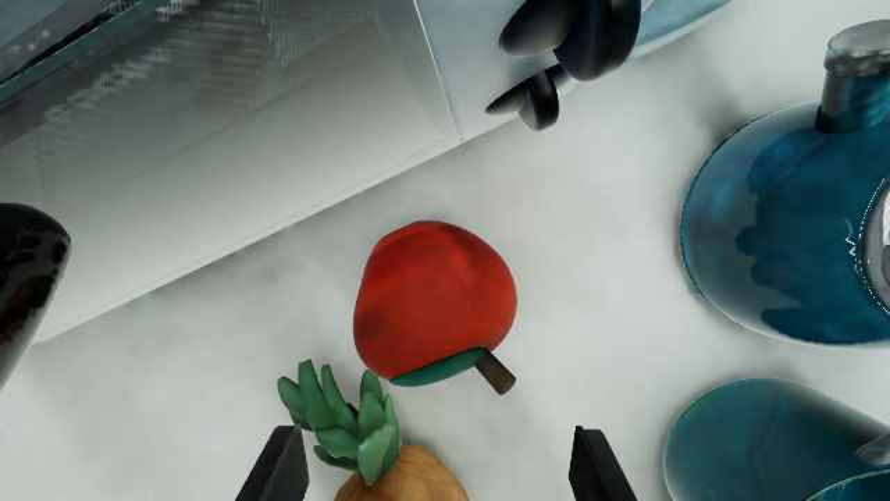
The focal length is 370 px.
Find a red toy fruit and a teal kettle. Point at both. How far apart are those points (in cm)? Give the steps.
Red toy fruit: pixel (405, 331), depth ≈ 15.2 cm
Teal kettle: pixel (759, 267), depth ≈ 16.5 cm
Difference across the image ≈ 15.8 cm
Depth difference = 16.5 − 15.2 = 1.3 cm
Distance = √(difference across the image² + depth difference²) = √(15.8² + 1.3²) = 15.9 cm
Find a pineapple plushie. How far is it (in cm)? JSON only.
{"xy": [376, 466], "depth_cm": 19.1}
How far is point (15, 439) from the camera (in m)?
0.273
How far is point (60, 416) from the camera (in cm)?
26.7
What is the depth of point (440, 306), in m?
0.152
